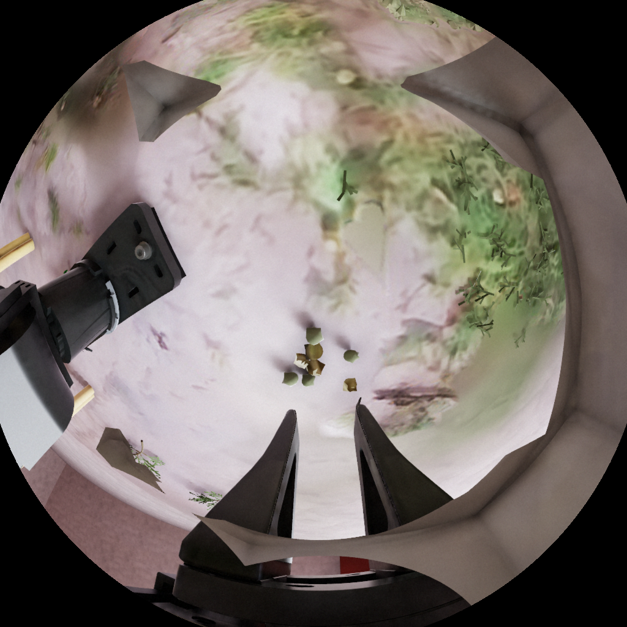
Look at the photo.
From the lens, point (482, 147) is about 10.6 cm away.
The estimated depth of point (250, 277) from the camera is 16.1 cm.
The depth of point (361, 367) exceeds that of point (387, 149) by 8.1 cm.
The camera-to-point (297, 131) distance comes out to 11.4 cm.
